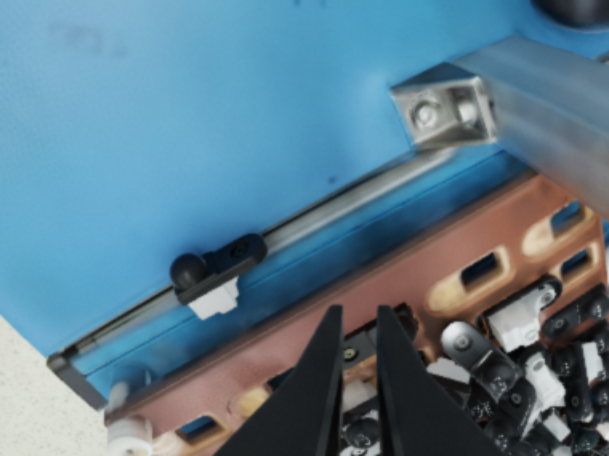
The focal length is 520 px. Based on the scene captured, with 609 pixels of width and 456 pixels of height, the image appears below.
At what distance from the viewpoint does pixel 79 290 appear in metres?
0.27

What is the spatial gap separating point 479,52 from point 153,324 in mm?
234

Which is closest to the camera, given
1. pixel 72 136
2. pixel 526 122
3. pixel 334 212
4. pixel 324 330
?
pixel 324 330

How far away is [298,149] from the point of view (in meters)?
0.26

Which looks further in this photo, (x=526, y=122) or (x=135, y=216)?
(x=135, y=216)

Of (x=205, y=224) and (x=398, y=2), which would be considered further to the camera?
(x=205, y=224)

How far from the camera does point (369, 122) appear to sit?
25.7 cm

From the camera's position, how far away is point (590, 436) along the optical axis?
330 millimetres

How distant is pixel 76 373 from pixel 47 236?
0.10 meters

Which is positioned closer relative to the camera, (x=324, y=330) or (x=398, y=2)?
(x=324, y=330)

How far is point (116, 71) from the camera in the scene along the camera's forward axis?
218 mm

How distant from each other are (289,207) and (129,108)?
0.10m

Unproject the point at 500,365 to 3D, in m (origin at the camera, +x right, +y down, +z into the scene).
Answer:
(0.107, 0.076, 0.262)

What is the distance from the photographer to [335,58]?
23.8cm

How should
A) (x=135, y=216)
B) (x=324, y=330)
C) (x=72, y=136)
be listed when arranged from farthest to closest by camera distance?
1. (x=135, y=216)
2. (x=72, y=136)
3. (x=324, y=330)

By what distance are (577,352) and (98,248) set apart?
298 millimetres

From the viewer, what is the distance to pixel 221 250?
0.27 metres

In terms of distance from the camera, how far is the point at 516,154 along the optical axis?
9.01 inches

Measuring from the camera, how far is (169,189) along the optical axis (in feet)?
0.82

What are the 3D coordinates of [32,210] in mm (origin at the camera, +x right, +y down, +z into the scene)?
(-138, -10, 238)

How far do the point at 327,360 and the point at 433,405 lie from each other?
24 millimetres

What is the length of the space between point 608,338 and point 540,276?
0.09m

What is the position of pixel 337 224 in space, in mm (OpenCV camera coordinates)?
(18, -2, 283)
